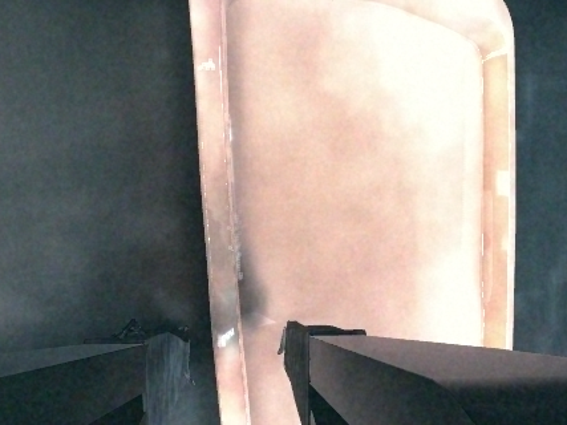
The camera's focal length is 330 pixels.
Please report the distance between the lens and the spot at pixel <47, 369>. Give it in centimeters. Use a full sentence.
The picture puts the spot at pixel <47, 369> at a depth of 3.9 centimetres.
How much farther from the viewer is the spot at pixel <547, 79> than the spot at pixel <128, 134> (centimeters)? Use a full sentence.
Relative to the camera, the spot at pixel <547, 79> is deeper than the spot at pixel <128, 134> by 11.2 centimetres.
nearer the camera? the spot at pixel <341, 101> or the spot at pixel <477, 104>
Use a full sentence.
Between the spot at pixel <341, 101> and the spot at pixel <477, 104>, the lens is nearest to the spot at pixel <341, 101>.
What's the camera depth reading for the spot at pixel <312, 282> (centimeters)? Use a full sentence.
Measured from the camera, the spot at pixel <312, 282> is 11.4 centimetres away.
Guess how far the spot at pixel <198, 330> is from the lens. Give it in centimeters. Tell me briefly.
The spot at pixel <198, 330> sits 9.6 centimetres from the camera.
